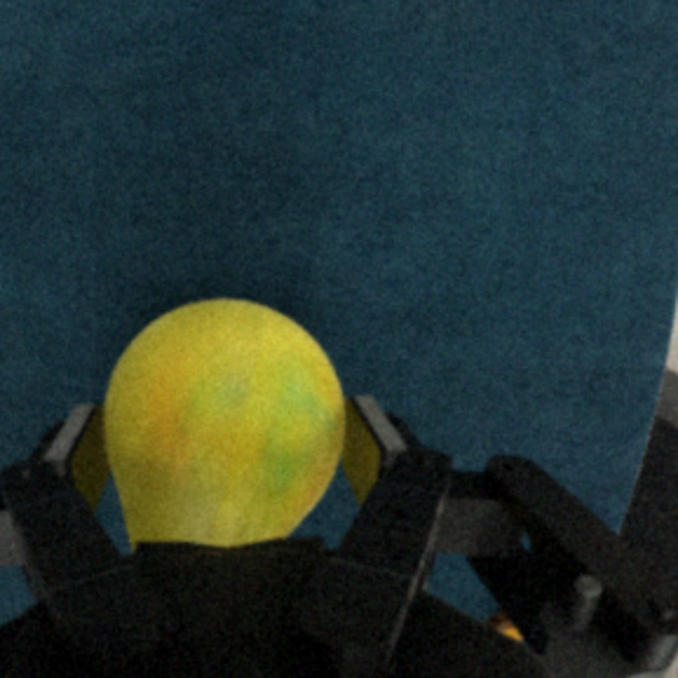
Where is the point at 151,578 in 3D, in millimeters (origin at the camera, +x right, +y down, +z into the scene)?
(-27, 35, 72)

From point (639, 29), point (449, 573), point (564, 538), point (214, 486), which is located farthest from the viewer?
point (449, 573)

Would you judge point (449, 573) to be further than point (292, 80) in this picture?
Yes

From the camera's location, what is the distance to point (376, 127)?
7.53 inches

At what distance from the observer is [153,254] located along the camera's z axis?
186 mm

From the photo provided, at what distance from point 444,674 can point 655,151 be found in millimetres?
247

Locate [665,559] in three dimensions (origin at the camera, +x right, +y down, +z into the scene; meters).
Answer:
(0.290, 0.180, 0.396)

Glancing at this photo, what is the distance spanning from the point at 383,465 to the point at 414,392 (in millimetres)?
106

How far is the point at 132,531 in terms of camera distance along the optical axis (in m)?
0.108

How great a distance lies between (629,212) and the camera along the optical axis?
0.739ft

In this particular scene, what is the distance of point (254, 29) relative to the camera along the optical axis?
172 millimetres

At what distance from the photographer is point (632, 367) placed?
249 millimetres

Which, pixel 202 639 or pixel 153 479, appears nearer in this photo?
pixel 202 639

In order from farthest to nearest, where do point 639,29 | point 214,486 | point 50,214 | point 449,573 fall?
point 449,573 → point 639,29 → point 50,214 → point 214,486

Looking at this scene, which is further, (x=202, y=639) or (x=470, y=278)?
(x=470, y=278)

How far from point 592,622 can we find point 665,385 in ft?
1.740

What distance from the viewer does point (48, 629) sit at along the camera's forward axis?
0.058 metres

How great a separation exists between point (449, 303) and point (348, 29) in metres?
0.111

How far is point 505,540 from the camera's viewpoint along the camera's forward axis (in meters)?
0.109

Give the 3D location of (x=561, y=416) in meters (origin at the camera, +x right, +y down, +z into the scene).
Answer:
(0.106, 0.035, 0.246)

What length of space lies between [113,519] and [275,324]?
5.11 inches

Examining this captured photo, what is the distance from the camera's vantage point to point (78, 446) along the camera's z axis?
0.112 m

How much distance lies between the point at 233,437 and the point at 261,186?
10.3 cm
